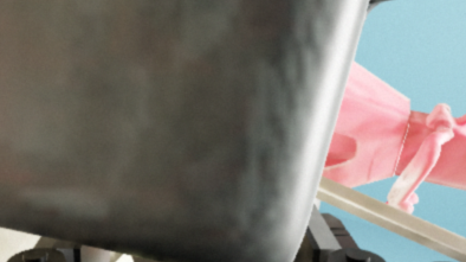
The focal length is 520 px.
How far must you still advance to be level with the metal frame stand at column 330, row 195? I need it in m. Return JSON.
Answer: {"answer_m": 0.214}
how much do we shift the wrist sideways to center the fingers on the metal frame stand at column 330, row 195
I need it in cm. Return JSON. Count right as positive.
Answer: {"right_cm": 9.7}
